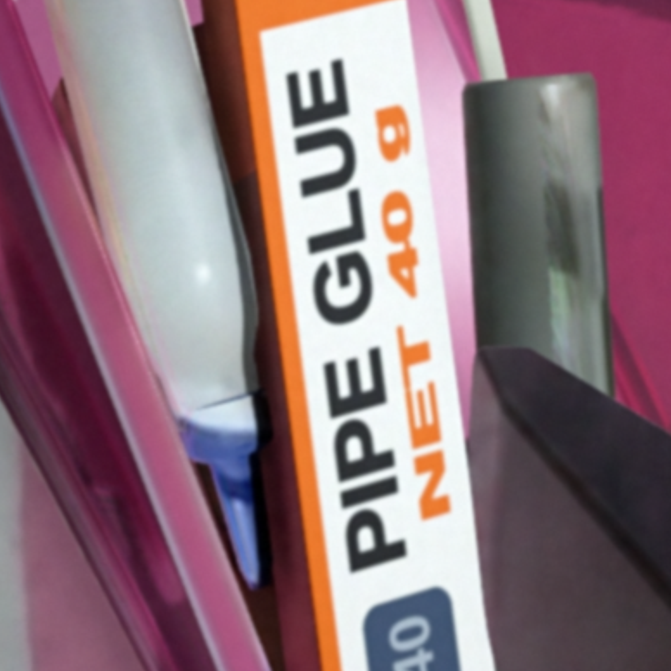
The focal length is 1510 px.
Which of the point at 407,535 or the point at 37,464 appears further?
the point at 37,464

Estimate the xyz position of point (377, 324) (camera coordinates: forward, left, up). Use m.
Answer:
(0.234, -0.007, 0.002)

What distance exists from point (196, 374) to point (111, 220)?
1.08 inches

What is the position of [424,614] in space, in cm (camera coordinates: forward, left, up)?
(23.5, -1.4, -4.3)

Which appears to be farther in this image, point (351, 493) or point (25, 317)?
point (25, 317)

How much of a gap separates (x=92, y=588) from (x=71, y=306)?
51 millimetres

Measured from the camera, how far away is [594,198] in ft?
0.756

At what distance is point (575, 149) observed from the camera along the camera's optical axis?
0.744 ft

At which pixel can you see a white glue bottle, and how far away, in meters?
(99, 4), 0.230 meters

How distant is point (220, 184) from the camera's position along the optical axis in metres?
0.237

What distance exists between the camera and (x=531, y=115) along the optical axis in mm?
224

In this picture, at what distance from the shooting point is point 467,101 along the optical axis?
23.1 centimetres

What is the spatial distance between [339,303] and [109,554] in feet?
0.229

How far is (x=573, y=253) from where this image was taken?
9.00 inches

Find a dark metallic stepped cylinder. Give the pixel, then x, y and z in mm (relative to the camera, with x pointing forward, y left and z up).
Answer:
[509, 206], at (228, -26, 20)

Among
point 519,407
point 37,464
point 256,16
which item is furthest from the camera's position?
point 37,464

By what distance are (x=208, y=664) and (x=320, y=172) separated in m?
0.096

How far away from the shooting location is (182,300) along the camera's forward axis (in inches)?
9.15

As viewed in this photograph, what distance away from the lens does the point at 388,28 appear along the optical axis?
0.773 ft
